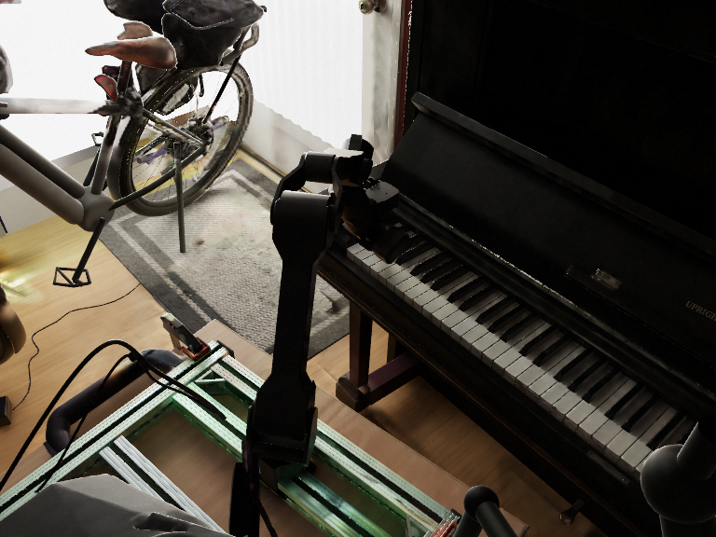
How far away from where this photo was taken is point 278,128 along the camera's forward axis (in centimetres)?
264.2

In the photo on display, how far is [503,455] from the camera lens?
1.768 meters

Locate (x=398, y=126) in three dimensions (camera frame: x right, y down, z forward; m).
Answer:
(0.132, -0.464, 2.070)

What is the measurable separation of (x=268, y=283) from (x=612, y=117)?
1468 mm

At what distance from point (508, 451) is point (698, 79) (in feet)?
3.843

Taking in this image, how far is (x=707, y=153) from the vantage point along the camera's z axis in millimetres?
947

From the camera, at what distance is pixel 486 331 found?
1.100 m

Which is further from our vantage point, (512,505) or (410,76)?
(512,505)

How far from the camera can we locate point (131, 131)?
6.737 feet

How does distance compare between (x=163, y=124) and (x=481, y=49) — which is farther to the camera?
(x=163, y=124)

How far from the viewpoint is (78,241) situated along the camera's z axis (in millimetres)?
2448

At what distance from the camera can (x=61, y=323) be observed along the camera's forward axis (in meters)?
2.127

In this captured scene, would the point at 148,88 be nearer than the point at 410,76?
No

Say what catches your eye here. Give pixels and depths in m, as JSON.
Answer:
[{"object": "black piano key lid", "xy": [597, 245], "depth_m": 1.058}, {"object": "bicycle", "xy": [167, 83], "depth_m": 2.056}]

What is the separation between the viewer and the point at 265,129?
272.6cm

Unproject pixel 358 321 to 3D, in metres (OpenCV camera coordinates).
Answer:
(0.001, 0.132, 1.591)

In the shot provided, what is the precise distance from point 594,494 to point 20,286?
2055mm

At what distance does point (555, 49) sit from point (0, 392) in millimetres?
1808
